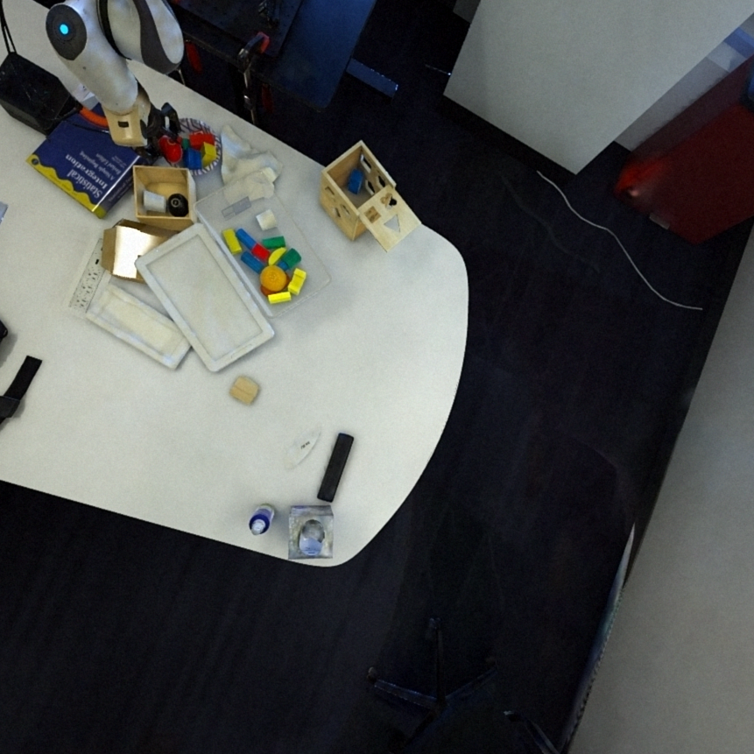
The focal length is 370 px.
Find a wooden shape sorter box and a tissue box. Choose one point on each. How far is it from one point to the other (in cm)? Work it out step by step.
Wooden shape sorter box: pixel (353, 222), depth ≈ 101.2 cm
Tissue box: pixel (317, 520), depth ≈ 96.1 cm
Gap across the image ≈ 80.1 cm
Depth gap = 101.2 − 96.1 = 5.1 cm
Distance = √(gap across the image² + depth gap²) = √(80.1² + 5.1²) = 80.3 cm
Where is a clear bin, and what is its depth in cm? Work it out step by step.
Pixel: (228, 200)
Opposite edges: (230, 264), (295, 221)
Size in the image = √((295 − 230)² + (264 − 221)²) = 78 px
Actual size ≈ 20.4 cm
Distance = focal length × actual size / size in the image = 370 × 20.4 / 78 = 96.8 cm
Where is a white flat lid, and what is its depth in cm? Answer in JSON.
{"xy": [188, 265], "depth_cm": 97.2}
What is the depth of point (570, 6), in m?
1.348
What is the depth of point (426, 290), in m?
1.149
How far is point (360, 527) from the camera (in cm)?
111.3
